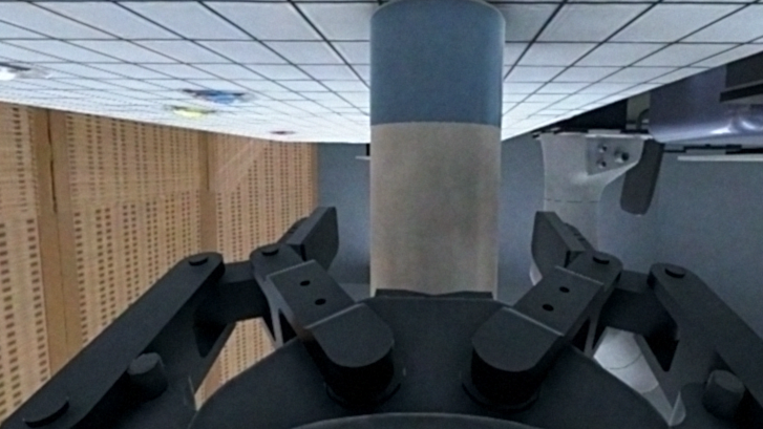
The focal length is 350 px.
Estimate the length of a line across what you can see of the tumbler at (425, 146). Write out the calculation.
True size: about 5.8 cm
Edges: (370, 146), (500, 146)
Size in the image = 500 - 370 = 130 px
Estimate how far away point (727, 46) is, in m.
0.195
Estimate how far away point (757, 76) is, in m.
0.281
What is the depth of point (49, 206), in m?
0.709
